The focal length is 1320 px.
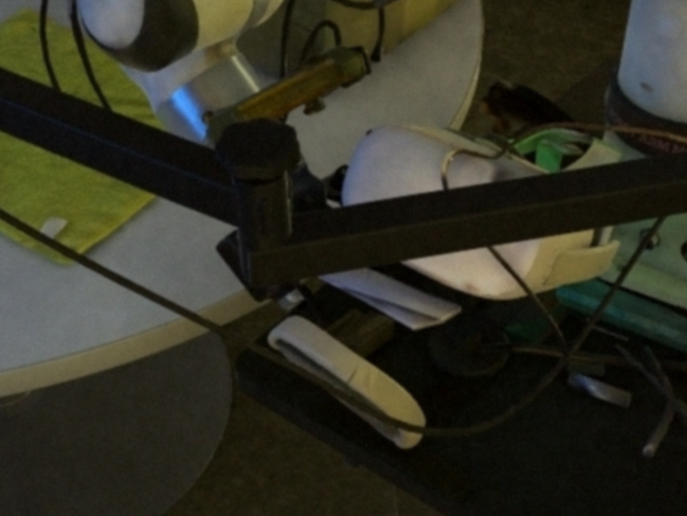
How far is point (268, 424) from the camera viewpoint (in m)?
2.031

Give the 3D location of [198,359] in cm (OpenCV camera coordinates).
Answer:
(-23.5, 16.4, 212.5)

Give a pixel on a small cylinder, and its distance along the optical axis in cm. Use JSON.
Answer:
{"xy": [601, 388], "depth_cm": 103.5}

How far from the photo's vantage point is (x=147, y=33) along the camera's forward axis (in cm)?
92.9

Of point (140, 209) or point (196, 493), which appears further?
point (196, 493)

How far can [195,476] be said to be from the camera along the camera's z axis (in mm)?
1945

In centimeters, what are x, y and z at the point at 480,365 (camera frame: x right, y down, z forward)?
(10.9, 8.6, 105.3)

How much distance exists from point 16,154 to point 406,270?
1.478ft

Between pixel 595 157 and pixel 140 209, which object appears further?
pixel 140 209

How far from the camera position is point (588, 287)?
42.51 inches

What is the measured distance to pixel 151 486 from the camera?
1925 millimetres

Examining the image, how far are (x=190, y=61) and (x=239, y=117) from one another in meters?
0.103

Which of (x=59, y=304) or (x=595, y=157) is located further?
(x=59, y=304)

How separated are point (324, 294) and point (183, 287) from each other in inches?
5.76

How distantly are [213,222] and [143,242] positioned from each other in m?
0.072

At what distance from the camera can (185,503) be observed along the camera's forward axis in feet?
6.264

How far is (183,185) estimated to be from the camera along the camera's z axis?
554 millimetres

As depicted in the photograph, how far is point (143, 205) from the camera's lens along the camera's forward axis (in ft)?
4.197
